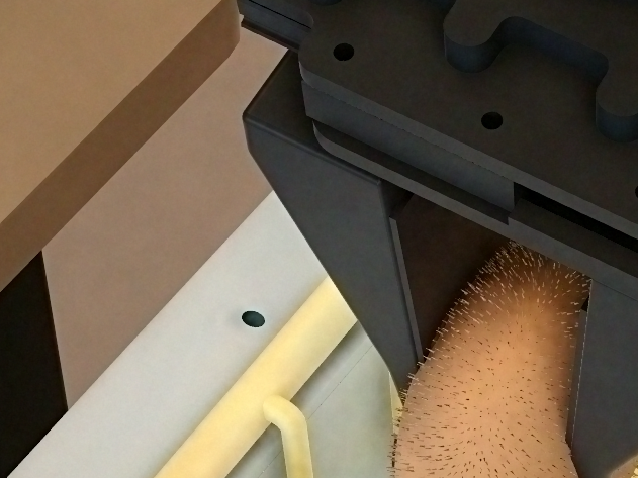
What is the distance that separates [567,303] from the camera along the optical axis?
0.377m

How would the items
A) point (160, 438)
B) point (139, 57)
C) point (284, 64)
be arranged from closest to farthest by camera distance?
point (284, 64), point (160, 438), point (139, 57)

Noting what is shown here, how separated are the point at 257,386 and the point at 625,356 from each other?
13.0cm

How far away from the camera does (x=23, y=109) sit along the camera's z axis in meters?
0.651

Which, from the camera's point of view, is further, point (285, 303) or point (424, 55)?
point (285, 303)

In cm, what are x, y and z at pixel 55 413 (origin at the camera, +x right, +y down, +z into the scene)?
(-7.8, 5.2, 84.6)

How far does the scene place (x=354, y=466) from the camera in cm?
50.7

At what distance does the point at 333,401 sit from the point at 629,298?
6.10 inches

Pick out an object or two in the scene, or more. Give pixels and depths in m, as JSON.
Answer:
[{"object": "yellow dish rack", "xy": [225, 426], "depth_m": 0.463}]

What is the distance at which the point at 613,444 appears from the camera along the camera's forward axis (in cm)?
37.0

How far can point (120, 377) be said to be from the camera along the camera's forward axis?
48.0cm

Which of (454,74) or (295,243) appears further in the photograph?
(295,243)

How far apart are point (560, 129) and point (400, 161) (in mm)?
24

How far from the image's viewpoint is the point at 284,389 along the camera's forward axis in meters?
0.470

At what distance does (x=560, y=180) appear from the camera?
1.064 ft

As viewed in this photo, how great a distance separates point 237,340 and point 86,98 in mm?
180

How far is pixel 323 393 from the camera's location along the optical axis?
480mm

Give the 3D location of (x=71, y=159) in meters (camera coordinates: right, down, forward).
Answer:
(-0.056, -0.018, 0.644)
